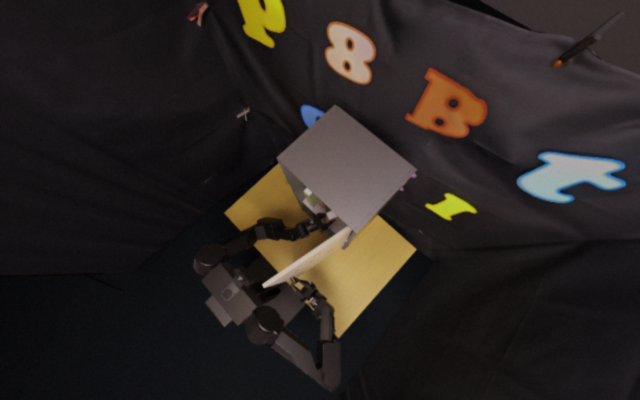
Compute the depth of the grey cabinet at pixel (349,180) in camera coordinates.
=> It's roughly 33.5 in from the lens.
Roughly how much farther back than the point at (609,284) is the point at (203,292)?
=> Approximately 63.7 in.
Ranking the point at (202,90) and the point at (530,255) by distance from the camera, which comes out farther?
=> The point at (202,90) is the more distant one.
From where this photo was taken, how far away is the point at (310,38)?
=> Somewhere near 36.4 in.
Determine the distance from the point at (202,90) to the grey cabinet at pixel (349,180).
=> Roughly 46.7 in.
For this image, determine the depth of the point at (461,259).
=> I'd say 70.1 in.
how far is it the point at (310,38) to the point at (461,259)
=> About 68.7 in.
